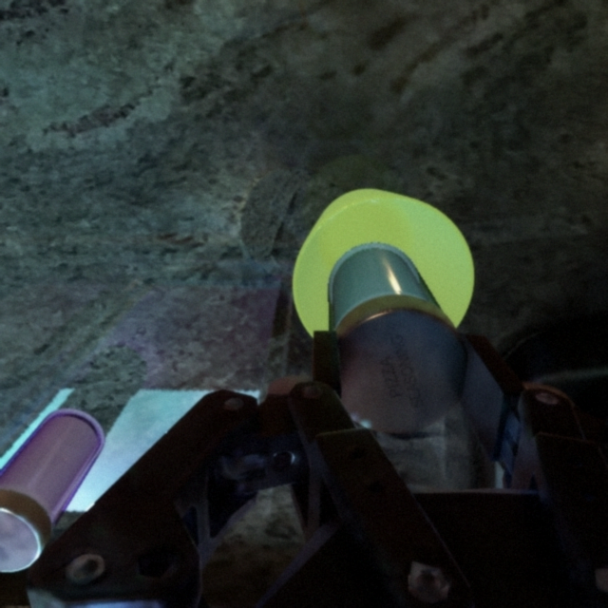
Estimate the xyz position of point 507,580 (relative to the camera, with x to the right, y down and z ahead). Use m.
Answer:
(0.031, 0.042, 0.077)

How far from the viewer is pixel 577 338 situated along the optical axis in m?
0.30

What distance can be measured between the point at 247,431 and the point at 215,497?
20mm

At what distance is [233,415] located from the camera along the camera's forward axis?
0.367 ft

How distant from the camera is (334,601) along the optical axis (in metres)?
0.07

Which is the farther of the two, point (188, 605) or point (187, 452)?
point (187, 452)

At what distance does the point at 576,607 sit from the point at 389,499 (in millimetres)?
28

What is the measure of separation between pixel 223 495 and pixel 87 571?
1.97 inches

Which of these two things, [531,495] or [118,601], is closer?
[118,601]

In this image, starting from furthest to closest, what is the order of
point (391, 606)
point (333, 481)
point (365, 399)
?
point (365, 399) > point (333, 481) > point (391, 606)

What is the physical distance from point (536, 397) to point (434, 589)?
69mm

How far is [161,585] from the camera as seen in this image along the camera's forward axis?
0.07 m

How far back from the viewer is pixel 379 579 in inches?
2.79

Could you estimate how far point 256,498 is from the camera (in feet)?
0.40

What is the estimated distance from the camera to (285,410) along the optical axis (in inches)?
4.92

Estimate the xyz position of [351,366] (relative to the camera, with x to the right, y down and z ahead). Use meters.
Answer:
(0.015, 0.019, 0.160)

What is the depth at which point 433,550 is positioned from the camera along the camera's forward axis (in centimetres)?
7.4
